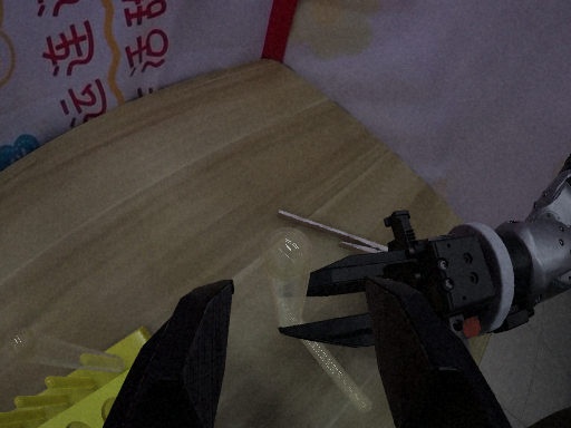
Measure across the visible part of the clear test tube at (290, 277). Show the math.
True size ≈ 1.2 cm
Opposite edges: (265, 277), (309, 277)
Apparent size = 309 - 265 = 44 px
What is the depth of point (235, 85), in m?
0.43
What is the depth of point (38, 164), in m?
0.27
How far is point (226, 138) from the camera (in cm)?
36.5
